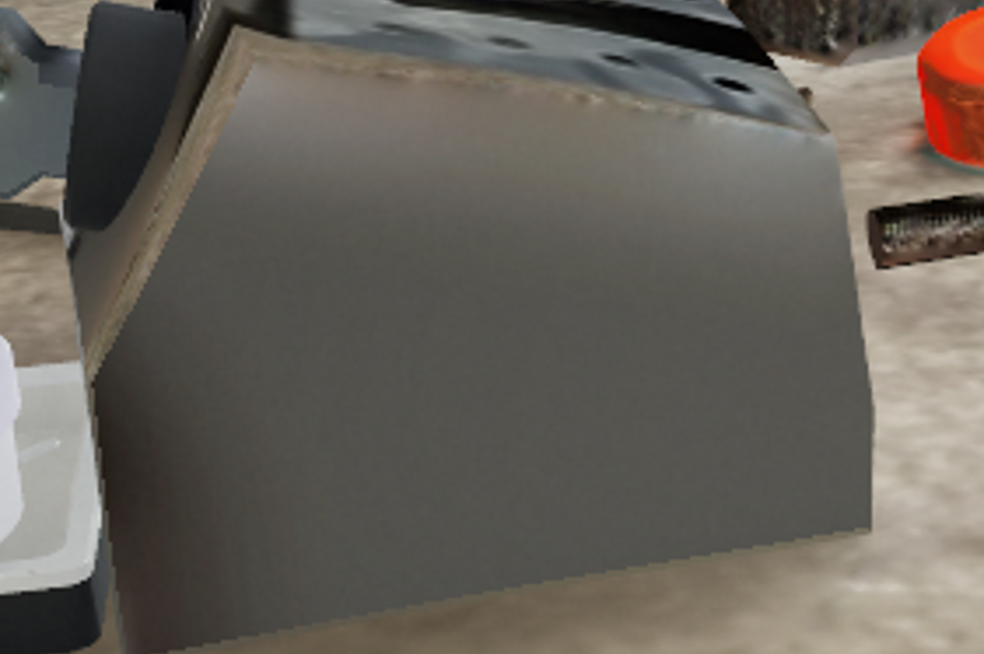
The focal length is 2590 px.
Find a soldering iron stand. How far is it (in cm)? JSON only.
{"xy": [435, 340], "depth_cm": 32.1}
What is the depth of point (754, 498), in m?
0.346
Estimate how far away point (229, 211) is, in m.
0.302
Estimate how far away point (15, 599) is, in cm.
32.7
